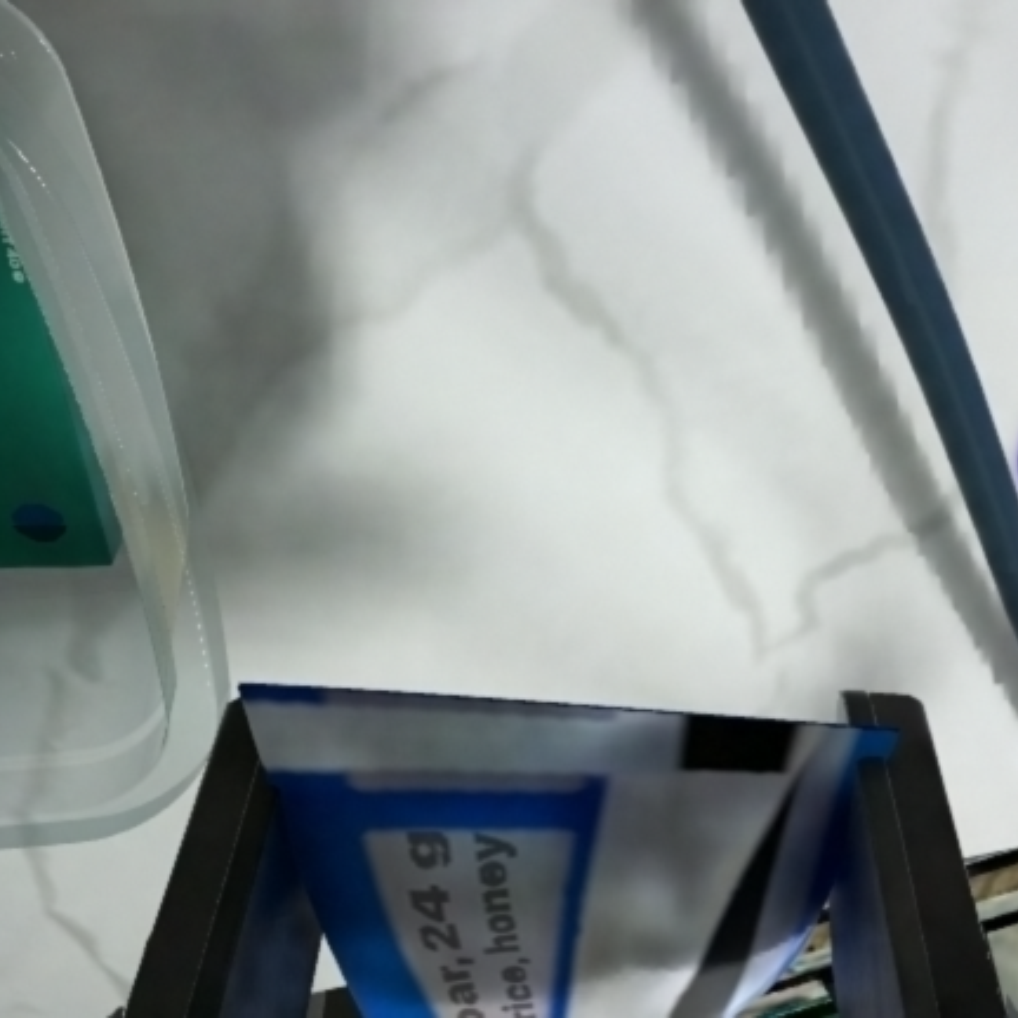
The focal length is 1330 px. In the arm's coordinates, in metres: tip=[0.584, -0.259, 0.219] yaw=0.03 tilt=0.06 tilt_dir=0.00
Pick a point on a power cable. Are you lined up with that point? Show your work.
Power cable: at (790, 41)
Spot straight below the gripper: (554, 109)
Error right in the picture: about 0.026 m
Error up in the picture: about 0.036 m
Picture right, in the arm's axes = (cos(yaw), sin(yaw)) = (cos(0.03), sin(0.03)) = (1.000, 0.030)
Picture up, in the arm's axes = (-sin(yaw), cos(yaw)) = (-0.030, 1.000)
Move = error right * picture right + error up * picture up = 0.026 * (1.000, 0.030) + 0.036 * (-0.030, 1.000) = (0.025, 0.037) m
Goal = tip + move = (0.584, -0.259) + (0.025, 0.037) = (0.609, -0.222) m
Length of the move = sqrt(0.025^2 + 0.037^2) = 0.045 m
Lined up (within 0.02 m)? 0.045 >= 0.02, so no
